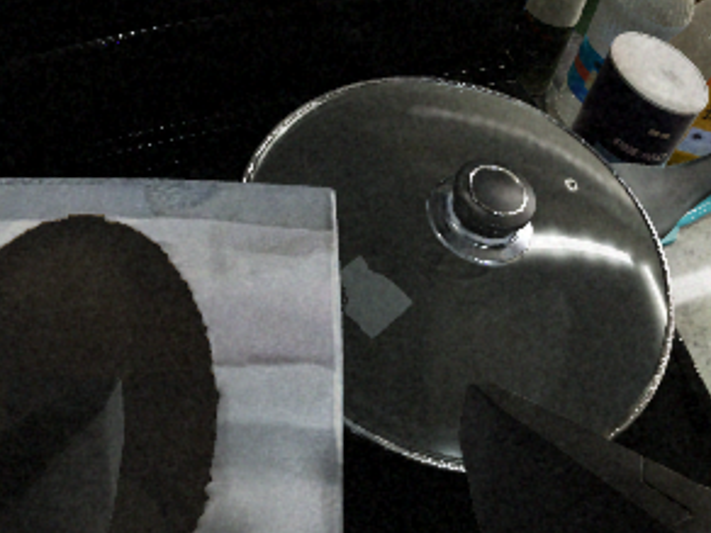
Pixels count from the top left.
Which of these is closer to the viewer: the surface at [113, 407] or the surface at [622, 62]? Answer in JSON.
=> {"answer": "surface at [113, 407]"}
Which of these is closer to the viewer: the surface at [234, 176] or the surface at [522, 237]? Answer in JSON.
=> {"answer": "surface at [522, 237]"}
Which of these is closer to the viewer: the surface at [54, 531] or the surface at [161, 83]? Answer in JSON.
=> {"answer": "surface at [54, 531]"}
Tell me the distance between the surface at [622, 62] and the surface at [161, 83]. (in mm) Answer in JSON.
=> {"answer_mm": 340}
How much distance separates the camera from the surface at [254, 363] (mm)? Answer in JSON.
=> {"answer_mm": 139}
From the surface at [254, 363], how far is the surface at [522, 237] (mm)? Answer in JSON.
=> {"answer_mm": 265}
